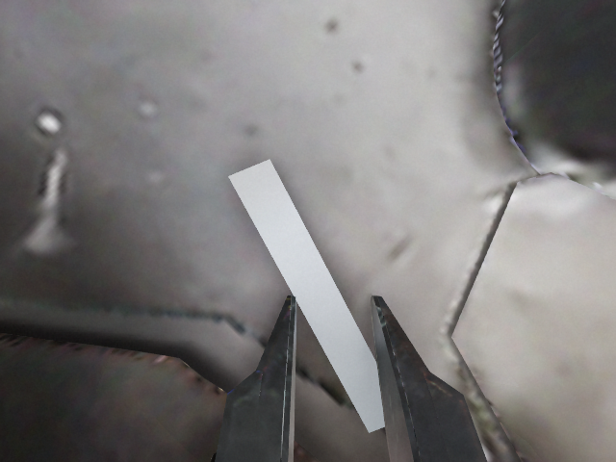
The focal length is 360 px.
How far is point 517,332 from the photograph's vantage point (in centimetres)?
9.4

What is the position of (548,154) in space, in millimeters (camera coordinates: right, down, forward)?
(65, -21, 98)

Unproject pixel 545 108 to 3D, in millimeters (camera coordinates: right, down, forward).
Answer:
(59, -30, 90)

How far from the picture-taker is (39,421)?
0.274 feet

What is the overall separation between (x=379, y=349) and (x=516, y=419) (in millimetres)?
44

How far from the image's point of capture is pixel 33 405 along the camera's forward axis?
8.5cm

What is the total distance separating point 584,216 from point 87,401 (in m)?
0.13

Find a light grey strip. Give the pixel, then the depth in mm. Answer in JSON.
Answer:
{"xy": [301, 261], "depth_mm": 100}

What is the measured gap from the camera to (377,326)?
9.4 centimetres

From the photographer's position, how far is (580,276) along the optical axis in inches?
3.62

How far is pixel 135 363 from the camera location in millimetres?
94

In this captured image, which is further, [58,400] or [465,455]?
[58,400]

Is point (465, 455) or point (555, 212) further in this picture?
point (555, 212)

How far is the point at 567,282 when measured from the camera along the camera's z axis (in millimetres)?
93

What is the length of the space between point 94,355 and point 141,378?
0.01 metres

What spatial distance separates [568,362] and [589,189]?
45 mm

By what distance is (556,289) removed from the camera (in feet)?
0.30

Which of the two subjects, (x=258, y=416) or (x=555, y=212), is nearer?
(x=258, y=416)
